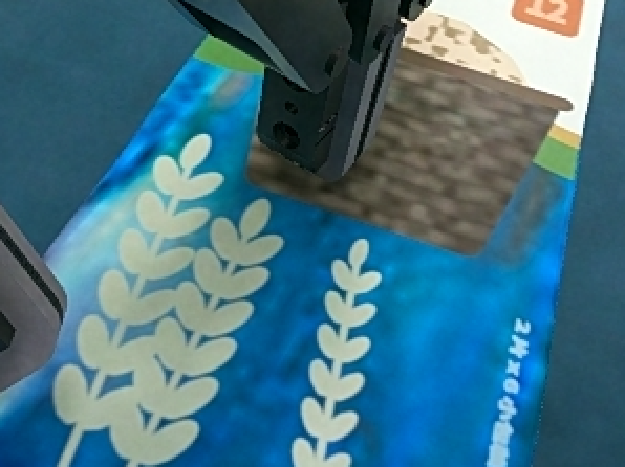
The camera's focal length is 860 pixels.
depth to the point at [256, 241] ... 18 cm.
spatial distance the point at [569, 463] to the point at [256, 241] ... 10 cm.
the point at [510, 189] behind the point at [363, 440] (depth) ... 4 cm.
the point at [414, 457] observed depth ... 15 cm.
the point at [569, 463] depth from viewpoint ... 21 cm.
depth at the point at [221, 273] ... 17 cm.
